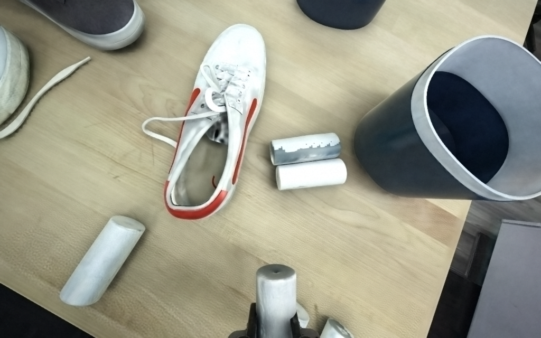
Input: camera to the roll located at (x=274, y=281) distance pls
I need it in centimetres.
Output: 13.0 centimetres
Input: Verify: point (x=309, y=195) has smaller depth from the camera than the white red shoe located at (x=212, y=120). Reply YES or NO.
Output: NO
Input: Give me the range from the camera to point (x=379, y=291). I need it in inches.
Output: 8.4 inches
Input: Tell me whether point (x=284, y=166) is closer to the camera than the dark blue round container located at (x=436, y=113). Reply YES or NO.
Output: YES
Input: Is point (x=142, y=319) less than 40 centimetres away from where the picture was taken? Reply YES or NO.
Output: YES
